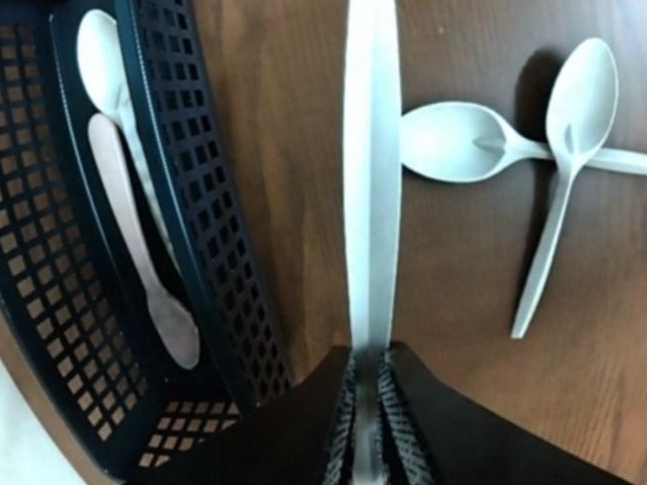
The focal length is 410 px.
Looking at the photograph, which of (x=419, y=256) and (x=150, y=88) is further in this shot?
(x=419, y=256)

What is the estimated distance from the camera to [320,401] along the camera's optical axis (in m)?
0.06

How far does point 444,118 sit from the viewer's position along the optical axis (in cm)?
17.7

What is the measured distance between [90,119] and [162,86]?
0.345ft

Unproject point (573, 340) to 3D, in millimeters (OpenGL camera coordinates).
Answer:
(153, -63, -217)

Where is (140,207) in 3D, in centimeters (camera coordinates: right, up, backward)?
(-10.6, 1.9, -22.2)

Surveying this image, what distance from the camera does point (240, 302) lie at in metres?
0.18

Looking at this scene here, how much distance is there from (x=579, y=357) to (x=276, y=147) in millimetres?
223

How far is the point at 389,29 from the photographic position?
0.07 metres

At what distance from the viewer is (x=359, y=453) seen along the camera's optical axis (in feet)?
0.35

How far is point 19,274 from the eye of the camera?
17.2 centimetres

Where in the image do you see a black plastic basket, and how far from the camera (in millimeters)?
[215, 264], 163 millimeters

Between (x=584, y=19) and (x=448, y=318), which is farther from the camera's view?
(x=448, y=318)

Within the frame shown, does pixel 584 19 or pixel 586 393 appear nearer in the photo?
pixel 584 19

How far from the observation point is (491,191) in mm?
193

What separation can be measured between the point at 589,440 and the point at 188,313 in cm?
30.4

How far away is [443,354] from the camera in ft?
0.76

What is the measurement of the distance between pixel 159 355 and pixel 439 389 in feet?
0.80

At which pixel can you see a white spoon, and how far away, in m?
(472, 134), 0.183 m
